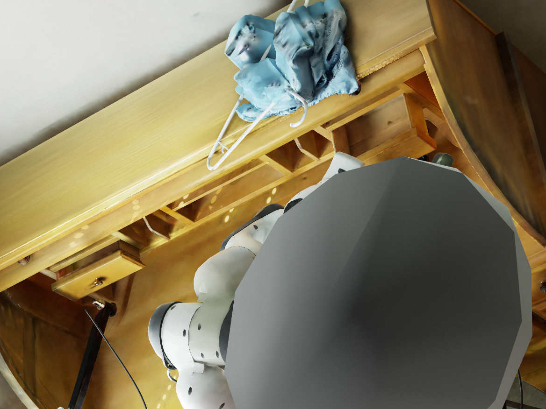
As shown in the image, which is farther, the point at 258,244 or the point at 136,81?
the point at 136,81

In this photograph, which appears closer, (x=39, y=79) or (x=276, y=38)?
(x=276, y=38)

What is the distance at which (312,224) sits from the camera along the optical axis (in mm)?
1900

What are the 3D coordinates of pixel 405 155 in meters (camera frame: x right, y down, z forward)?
(0.276, -0.102, 3.872)

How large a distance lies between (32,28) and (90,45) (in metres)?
0.143

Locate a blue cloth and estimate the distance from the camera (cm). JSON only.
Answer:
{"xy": [301, 70], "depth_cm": 370.1}

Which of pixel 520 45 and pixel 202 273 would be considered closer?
pixel 202 273

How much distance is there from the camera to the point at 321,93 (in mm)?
3751

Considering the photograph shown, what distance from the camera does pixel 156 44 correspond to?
4.005 m

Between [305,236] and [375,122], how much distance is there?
208.7 centimetres

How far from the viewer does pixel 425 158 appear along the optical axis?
401.2 centimetres

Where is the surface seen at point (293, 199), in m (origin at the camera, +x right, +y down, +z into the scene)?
(0.039, -0.010, 3.605)

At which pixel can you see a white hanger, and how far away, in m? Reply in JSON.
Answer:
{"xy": [223, 129], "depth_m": 3.856}

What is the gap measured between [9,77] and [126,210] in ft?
1.261

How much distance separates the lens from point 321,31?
3.739m

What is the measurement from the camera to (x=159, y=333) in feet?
11.089

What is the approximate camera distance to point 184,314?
336.5cm

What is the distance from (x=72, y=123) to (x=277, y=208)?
0.709 m

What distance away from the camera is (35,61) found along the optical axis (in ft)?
13.086
